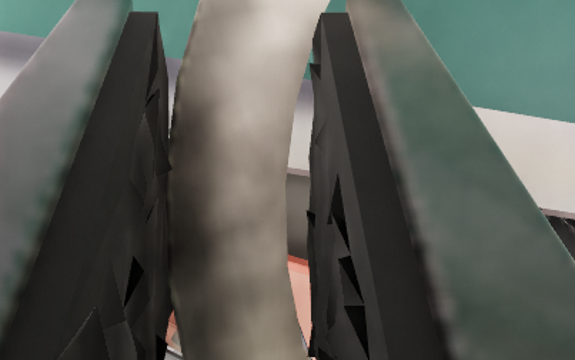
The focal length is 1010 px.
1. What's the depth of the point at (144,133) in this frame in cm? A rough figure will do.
roughly 6cm
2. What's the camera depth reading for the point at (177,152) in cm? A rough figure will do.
roughly 7cm
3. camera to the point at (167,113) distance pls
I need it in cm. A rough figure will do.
roughly 7cm
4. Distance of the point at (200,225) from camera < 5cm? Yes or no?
no
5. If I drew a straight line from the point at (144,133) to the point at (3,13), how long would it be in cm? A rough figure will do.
roughly 7cm
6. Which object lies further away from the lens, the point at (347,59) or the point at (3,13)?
the point at (3,13)
